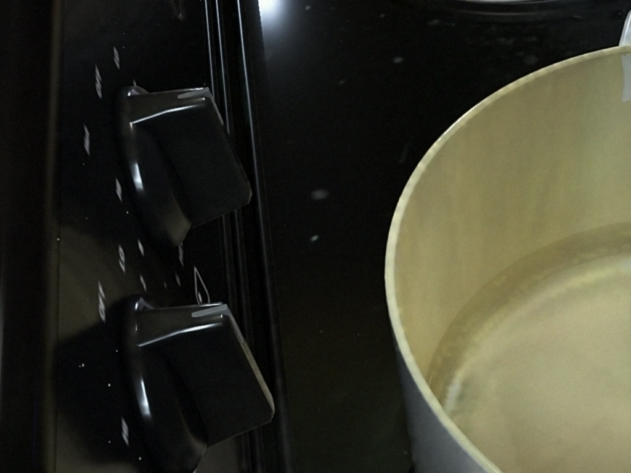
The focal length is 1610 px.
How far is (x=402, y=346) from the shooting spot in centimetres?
50.6

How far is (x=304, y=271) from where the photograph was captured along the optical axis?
70.1 centimetres

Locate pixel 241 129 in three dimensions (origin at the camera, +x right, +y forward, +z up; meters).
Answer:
(-0.035, 0.764, 0.051)

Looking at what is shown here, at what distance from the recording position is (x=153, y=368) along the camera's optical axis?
353 mm

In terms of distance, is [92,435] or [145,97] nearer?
[92,435]

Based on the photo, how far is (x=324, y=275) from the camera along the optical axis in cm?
69.9

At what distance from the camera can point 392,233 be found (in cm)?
54.1

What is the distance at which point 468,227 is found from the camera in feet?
2.005

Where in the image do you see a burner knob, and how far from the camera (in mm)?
(158,146), 408 mm

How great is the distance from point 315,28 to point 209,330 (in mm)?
481

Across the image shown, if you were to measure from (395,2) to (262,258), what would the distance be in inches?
7.65

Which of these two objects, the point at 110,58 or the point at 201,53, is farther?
the point at 201,53

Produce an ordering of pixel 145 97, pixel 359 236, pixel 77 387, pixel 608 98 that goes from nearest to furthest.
1. pixel 77 387
2. pixel 145 97
3. pixel 608 98
4. pixel 359 236

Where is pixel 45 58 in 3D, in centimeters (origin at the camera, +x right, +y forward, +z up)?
(-6.1, 36.2, 4.0)

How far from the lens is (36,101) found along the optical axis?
1.147 feet

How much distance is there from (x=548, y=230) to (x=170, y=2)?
201 mm

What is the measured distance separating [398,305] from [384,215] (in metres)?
0.190

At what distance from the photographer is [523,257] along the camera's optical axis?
25.59 inches
